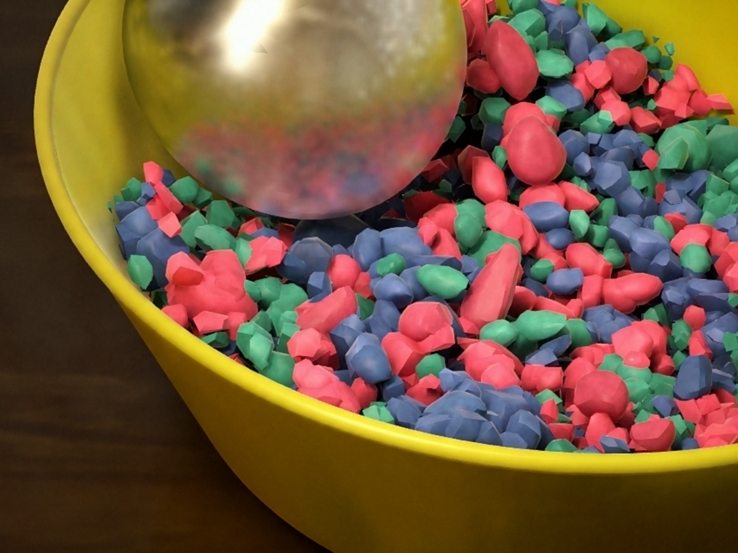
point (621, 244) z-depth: 51.8 cm
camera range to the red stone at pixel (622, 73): 53.4 cm
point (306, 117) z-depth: 48.0 cm
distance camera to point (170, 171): 50.4 cm
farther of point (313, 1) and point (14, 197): point (14, 197)
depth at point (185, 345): 42.3 cm
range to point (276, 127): 48.1 cm
